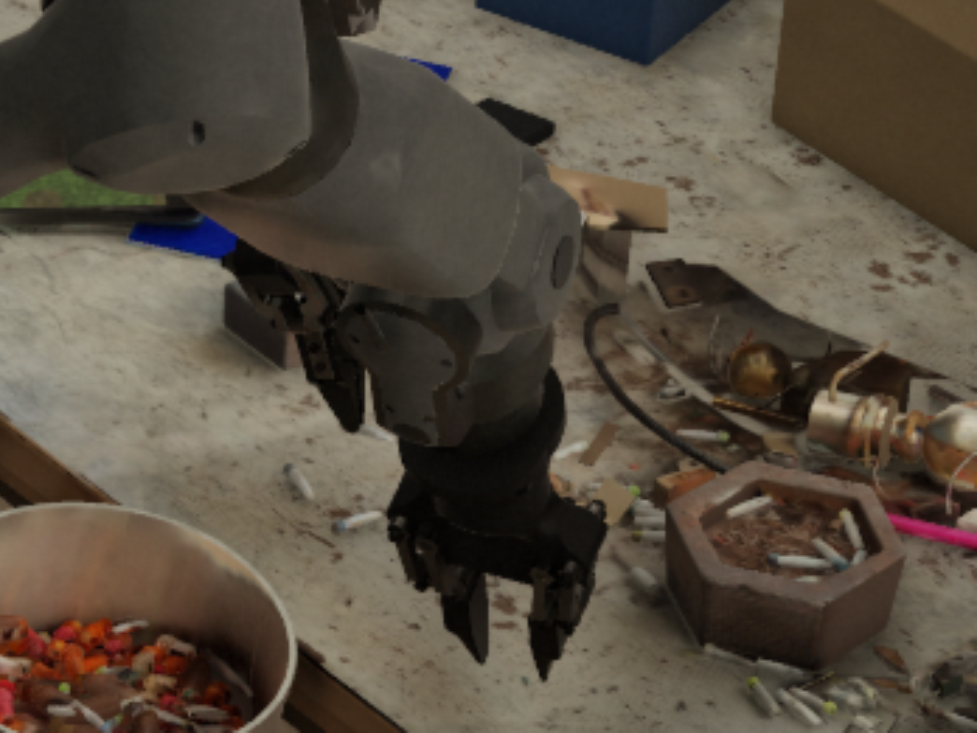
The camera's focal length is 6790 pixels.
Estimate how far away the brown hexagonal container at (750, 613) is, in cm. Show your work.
Actual size ≈ 11.3 cm
Edge pixels: (665, 541), (898, 590)
Size in the image = sqrt((898 - 665)^2 + (590 - 541)^2) = 238 px
Depth = focal length * actual size / size in the image = 6790 * 11.3 / 238 = 322.4 cm
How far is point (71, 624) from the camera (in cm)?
327.8
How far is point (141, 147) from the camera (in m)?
2.368
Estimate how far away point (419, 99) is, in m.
2.529
